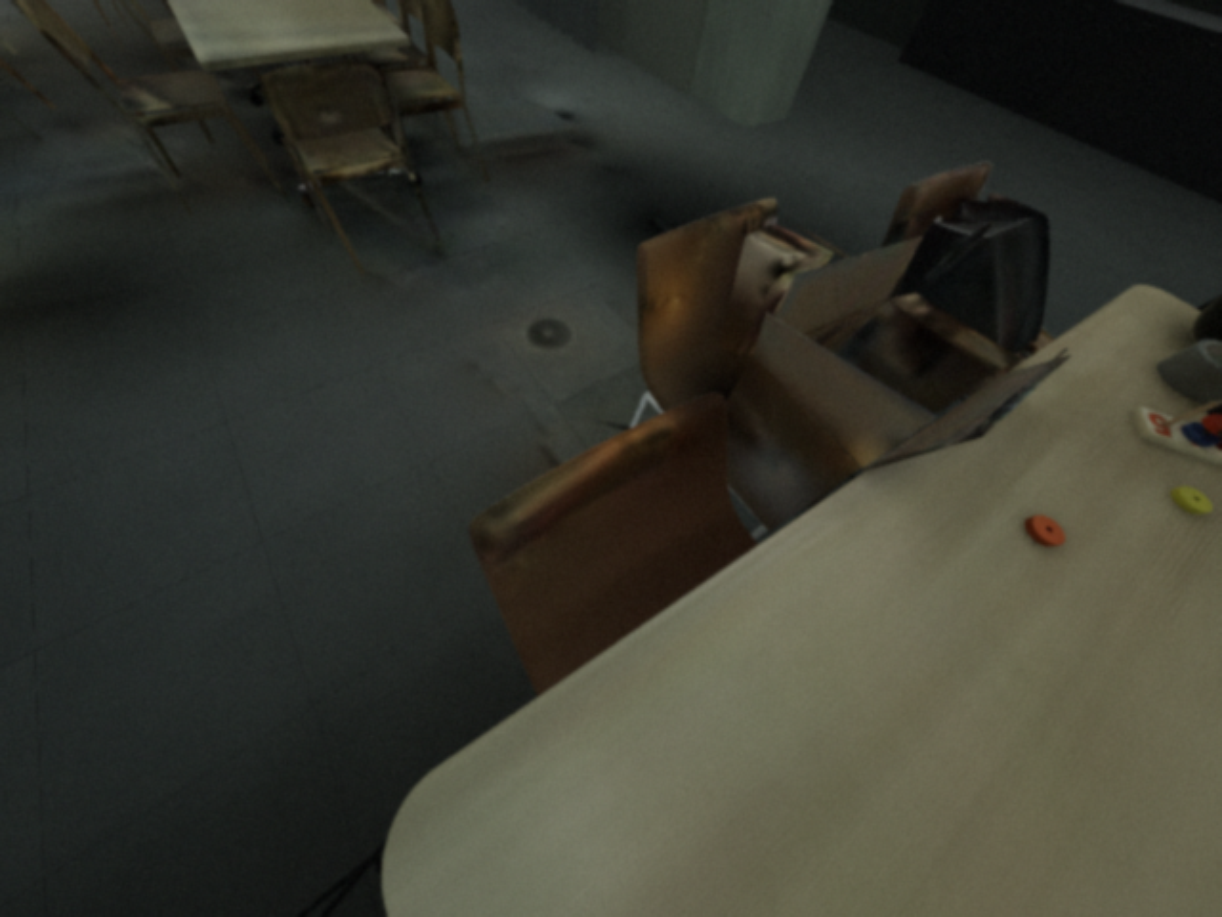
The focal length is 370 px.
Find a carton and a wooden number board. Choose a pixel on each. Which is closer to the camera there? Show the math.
Carton: pixel (911, 373), depth ≈ 67.2 cm
Wooden number board: pixel (1173, 434), depth ≈ 52.9 cm
Comparison: 52.9 < 67.2
Closer: wooden number board
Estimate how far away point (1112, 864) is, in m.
0.300
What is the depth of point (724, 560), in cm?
65.4
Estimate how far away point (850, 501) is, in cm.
44.1
